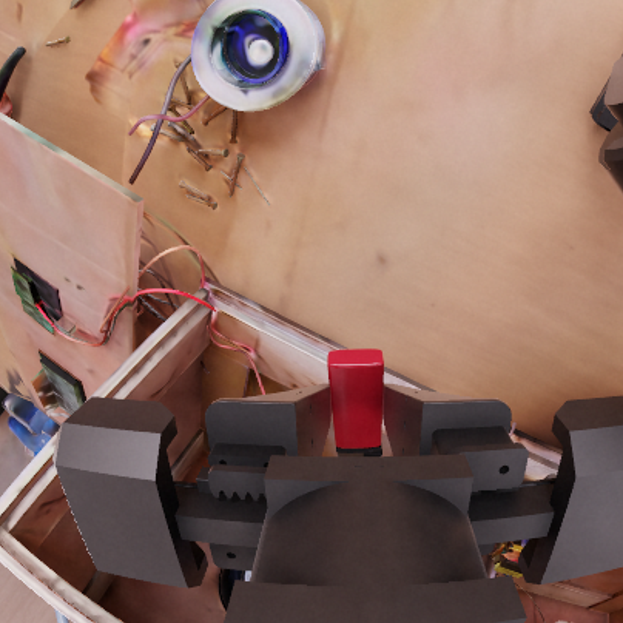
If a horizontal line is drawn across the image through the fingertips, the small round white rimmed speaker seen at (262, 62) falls above it.
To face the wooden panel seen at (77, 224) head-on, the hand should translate 199 mm to the left and 77 mm up.
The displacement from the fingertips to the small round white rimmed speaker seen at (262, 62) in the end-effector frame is 53 mm to the left, 163 mm up and 53 mm forward.
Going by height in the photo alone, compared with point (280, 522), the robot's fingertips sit higher.
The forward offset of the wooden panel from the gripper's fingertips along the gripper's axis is 90 mm.
